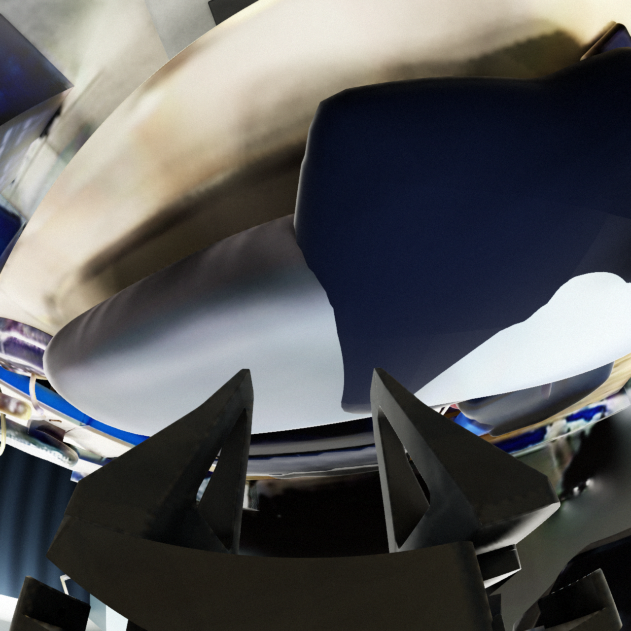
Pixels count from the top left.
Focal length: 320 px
[INFO] point x=501, y=256 z-depth: 5.3 in
[INFO] camera range to the grey padded ironing board at x=110, y=352: 7.8 in
[INFO] sensor-to-point x=432, y=356 distance: 8.2 in
[INFO] camera depth of point x=312, y=359: 8.2 in
[INFO] point-to-point distance the grey padded ironing board at x=110, y=352–point x=223, y=359: 3.5 in
[INFO] lens-to-point x=88, y=372 distance: 8.7 in
